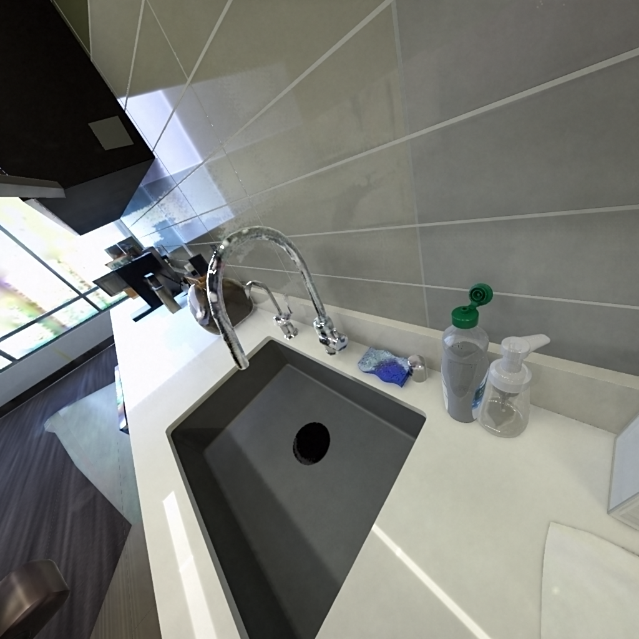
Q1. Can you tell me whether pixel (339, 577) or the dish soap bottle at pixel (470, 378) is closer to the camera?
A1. That would be the dish soap bottle at pixel (470, 378).

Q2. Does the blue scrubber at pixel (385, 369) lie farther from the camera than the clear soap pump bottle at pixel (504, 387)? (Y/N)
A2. Y.

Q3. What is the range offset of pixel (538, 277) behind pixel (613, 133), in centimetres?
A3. That's about 9.2cm.

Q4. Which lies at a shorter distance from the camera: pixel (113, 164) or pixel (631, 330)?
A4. Pixel (631, 330), I think.

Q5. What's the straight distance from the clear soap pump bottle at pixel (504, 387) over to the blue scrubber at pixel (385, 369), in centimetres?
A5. They're about 22.7cm apart.

